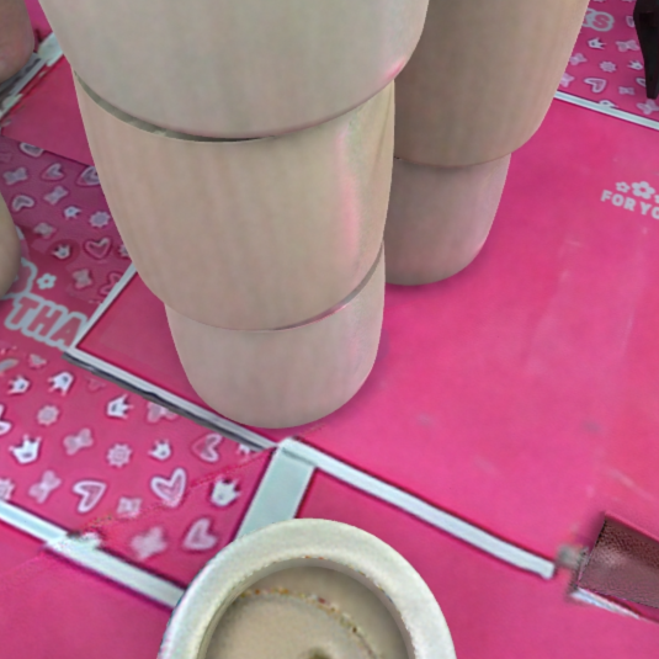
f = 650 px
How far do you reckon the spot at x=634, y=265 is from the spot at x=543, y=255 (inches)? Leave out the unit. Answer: 2.8
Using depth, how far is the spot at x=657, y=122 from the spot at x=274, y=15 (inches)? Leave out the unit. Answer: 21.1
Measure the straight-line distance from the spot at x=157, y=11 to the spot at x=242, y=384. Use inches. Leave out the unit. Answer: 9.5
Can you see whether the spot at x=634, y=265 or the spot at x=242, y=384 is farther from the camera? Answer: spot at x=634, y=265
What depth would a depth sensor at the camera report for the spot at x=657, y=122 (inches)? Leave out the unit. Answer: 23.3
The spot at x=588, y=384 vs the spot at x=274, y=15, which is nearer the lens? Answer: spot at x=274, y=15
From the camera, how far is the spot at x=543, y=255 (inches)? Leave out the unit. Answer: 20.4
